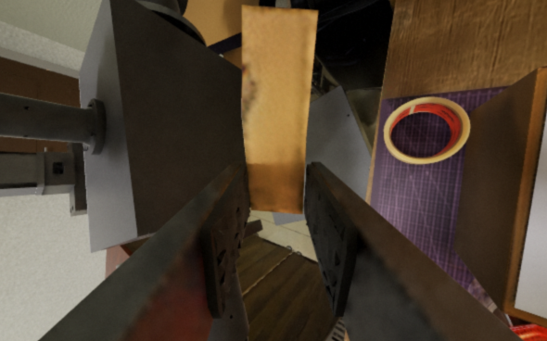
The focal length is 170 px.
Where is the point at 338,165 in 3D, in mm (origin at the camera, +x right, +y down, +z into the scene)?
(300, -26, 769)

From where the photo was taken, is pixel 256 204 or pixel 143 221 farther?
pixel 143 221

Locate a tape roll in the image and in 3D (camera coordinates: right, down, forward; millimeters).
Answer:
(459, 132), at (244, -50, 215)

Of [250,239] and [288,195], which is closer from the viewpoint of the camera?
[288,195]

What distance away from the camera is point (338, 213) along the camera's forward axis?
0.037m

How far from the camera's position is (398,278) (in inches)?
0.86

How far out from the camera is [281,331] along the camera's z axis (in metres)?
0.687

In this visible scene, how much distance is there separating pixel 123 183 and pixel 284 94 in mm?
182

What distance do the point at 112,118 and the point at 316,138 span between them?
0.753 m

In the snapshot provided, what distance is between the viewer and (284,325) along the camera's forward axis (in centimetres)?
71.0

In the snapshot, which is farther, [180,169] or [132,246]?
[132,246]

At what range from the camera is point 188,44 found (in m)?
0.268

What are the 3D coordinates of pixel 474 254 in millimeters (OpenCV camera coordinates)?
(229, 95, 191)

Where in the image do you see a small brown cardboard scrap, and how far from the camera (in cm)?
[271,170], 7.1 cm

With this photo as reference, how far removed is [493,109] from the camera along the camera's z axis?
0.179 meters

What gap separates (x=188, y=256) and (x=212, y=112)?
0.264m

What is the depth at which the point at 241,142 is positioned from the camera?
29.0cm

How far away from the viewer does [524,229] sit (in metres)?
0.133

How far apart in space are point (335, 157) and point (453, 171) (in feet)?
1.746
